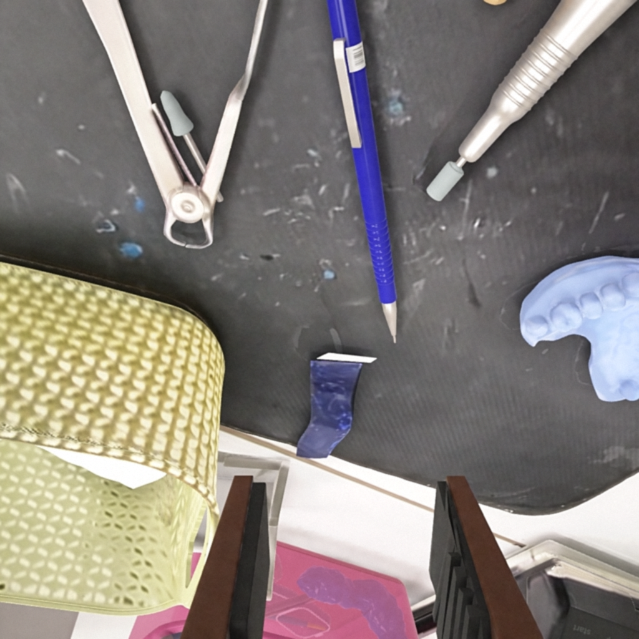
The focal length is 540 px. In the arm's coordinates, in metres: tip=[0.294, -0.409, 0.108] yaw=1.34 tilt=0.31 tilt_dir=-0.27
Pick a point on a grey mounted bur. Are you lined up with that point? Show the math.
Grey mounted bur: pixel (448, 177)
Going straight down, the gripper lands at: (340, 256)
Offset right in the image ≈ 0.033 m
Offset up in the image ≈ 0.040 m
Image right, in the arm's axes = (cos(yaw), sin(yaw)) = (cos(1.34), sin(1.34)) = (0.229, 0.973)
Image up, in the arm's axes = (-sin(yaw), cos(yaw)) = (-0.973, 0.229)
Move = offset right · image right + offset up · image up = 0.033 · (0.229, 0.973) + 0.040 · (-0.973, 0.229) = (-0.031, 0.041) m
New position = tip + move = (0.294, -0.409) + (-0.031, 0.041) = (0.263, -0.368) m
Length of the move = √((-0.031)² + 0.041²) = 0.051 m
Lined up (within 0.02 m)? 0.051 ≥ 0.02, so no
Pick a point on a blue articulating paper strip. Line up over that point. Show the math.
Blue articulating paper strip: pixel (329, 397)
Going straight down, the gripper lands at: (340, 256)
Offset right in the image ≈ -0.003 m
Offset up in the image ≈ -0.078 m
Image right, in the arm's axes = (cos(yaw), sin(yaw)) = (cos(1.34), sin(1.34)) = (0.229, 0.973)
Image up, in the arm's axes = (-sin(yaw), cos(yaw)) = (-0.973, 0.229)
Move = offset right · image right + offset up · image up = -0.003 · (0.229, 0.973) + (-0.078) · (-0.973, 0.229) = (0.075, -0.021) m
New position = tip + move = (0.294, -0.409) + (0.075, -0.021) = (0.369, -0.430) m
Length of the move = √(0.075² + (-0.021)²) = 0.078 m
Already lined up (within 0.02 m)? 0.078 ≥ 0.02, so no
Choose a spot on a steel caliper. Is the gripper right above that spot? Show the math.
Steel caliper: pixel (157, 150)
Going straight down, the gripper lands at: (340, 256)
Offset right in the image ≈ -0.060 m
Offset up in the image ≈ 0.045 m
Image right, in the arm's axes = (cos(yaw), sin(yaw)) = (cos(1.34), sin(1.34)) = (0.229, 0.973)
Image up, in the arm's axes = (-sin(yaw), cos(yaw)) = (-0.973, 0.229)
Move = offset right · image right + offset up · image up = -0.060 · (0.229, 0.973) + 0.045 · (-0.973, 0.229) = (-0.058, -0.048) m
New position = tip + move = (0.294, -0.409) + (-0.058, -0.048) = (0.236, -0.457) m
Length of the move = √((-0.058)² + (-0.048)²) = 0.075 m
Lined up (within 0.02 m)? 0.075 ≥ 0.02, so no
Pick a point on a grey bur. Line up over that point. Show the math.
Grey bur: pixel (172, 108)
Going straight down, the gripper lands at: (340, 256)
Offset right in the image ≈ -0.053 m
Offset up in the image ≈ 0.059 m
Image right, in the arm's axes = (cos(yaw), sin(yaw)) = (cos(1.34), sin(1.34)) = (0.229, 0.973)
Image up, in the arm's axes = (-sin(yaw), cos(yaw)) = (-0.973, 0.229)
Move = offset right · image right + offset up · image up = -0.053 · (0.229, 0.973) + 0.059 · (-0.973, 0.229) = (-0.070, -0.038) m
New position = tip + move = (0.294, -0.409) + (-0.070, -0.038) = (0.224, -0.447) m
Length of the move = √((-0.070)² + (-0.038)²) = 0.080 m
Already lined up (within 0.02 m)? 0.080 ≥ 0.02, so no
